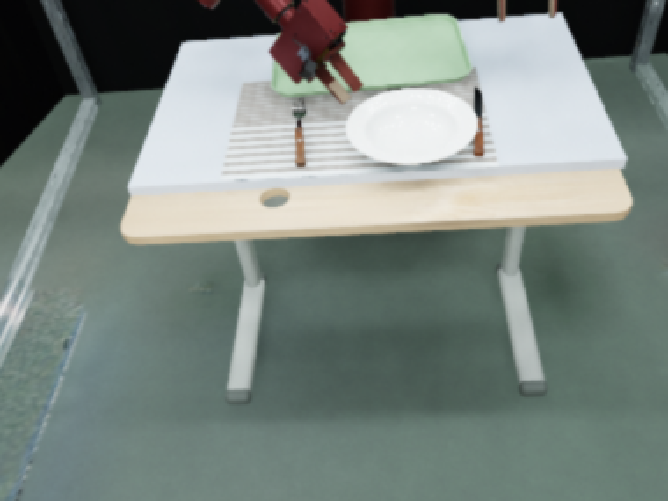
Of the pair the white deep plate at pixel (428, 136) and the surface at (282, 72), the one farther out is the surface at (282, 72).
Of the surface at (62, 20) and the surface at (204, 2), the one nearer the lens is the surface at (204, 2).
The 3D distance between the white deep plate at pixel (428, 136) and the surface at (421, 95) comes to 8.6 cm.
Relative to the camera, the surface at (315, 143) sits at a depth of 113.8 cm.
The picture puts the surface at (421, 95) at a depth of 114.9 cm.
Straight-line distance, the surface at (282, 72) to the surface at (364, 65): 16.3 cm.
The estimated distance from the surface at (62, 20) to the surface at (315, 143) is 167.9 cm.
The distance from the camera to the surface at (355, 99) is 122.5 cm.
